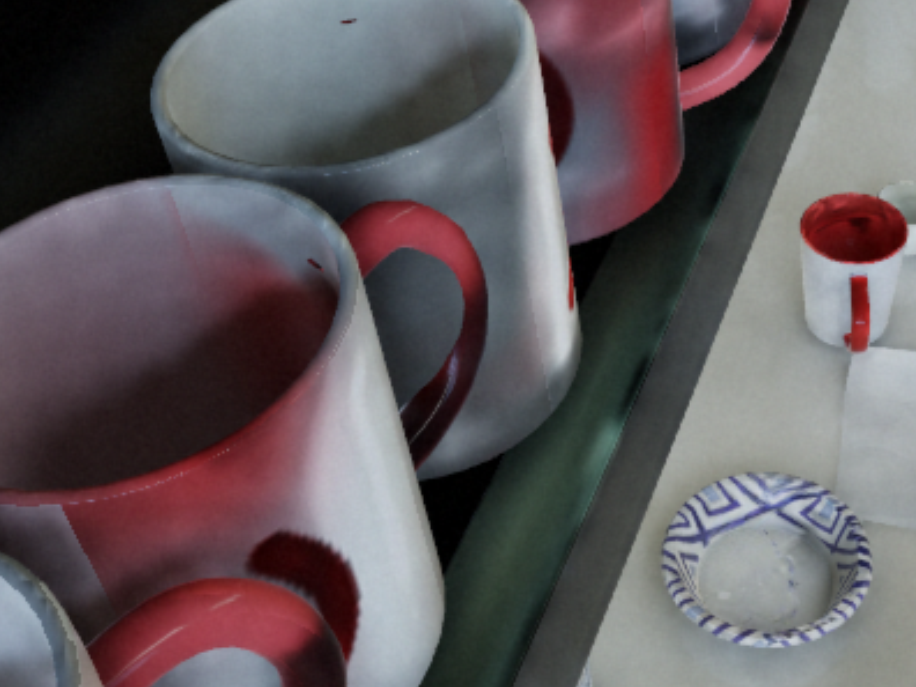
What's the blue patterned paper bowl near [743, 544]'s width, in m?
0.152 m.
